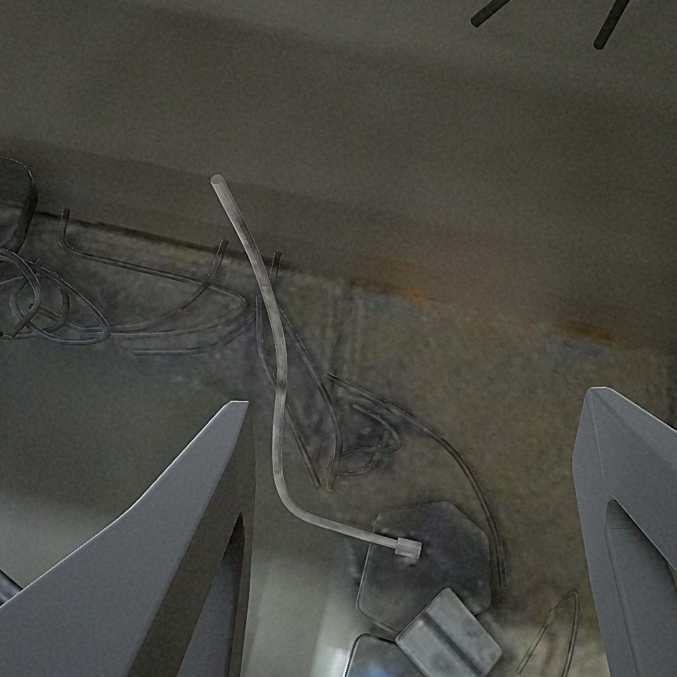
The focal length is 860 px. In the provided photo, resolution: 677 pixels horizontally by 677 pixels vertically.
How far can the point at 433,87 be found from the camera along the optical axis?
1147 millimetres

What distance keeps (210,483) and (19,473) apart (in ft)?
2.945

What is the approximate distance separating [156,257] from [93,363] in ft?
0.489

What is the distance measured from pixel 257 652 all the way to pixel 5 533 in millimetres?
288

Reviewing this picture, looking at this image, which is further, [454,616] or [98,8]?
[98,8]

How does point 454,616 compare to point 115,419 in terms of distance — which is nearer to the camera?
point 454,616

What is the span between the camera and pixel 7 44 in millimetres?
1134

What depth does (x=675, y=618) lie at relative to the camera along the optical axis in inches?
3.85

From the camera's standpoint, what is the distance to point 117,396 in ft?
3.127

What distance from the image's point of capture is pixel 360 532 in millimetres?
837

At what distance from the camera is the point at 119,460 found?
0.925 m

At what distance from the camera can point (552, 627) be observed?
883 millimetres

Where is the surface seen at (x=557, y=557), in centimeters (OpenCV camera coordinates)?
(23.3, 23.3, 91.1)

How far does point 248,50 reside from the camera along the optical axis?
115.3 centimetres

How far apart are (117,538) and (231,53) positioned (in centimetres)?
115.3

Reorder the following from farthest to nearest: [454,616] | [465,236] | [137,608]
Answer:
[465,236], [454,616], [137,608]

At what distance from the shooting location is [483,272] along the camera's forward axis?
1.040 meters

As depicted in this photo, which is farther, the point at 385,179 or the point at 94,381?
the point at 385,179

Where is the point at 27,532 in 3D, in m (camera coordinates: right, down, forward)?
(-0.321, 0.201, 0.890)

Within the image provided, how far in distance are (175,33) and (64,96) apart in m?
0.173

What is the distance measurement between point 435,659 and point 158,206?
1.997 ft

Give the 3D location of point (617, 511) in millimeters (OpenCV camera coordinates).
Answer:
(34, 21, 103)

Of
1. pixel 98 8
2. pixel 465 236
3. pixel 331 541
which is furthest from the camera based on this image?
pixel 98 8
